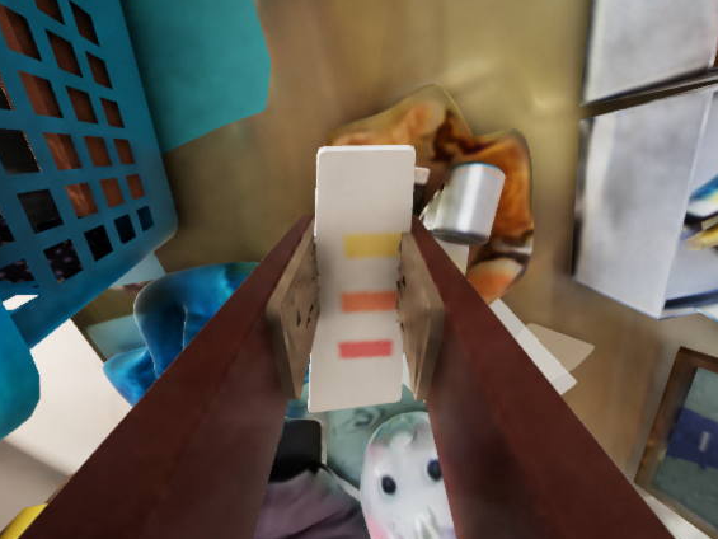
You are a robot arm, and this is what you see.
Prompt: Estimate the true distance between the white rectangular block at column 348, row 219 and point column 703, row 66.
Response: I'd say 6.9 inches.

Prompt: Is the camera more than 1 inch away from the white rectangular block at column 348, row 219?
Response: yes

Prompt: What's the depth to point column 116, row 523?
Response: It's roughly 0.6 inches from the lens.

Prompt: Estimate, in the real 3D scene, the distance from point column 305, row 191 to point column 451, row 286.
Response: The distance is about 6.0 inches.

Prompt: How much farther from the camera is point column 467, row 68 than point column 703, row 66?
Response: by 1.8 inches

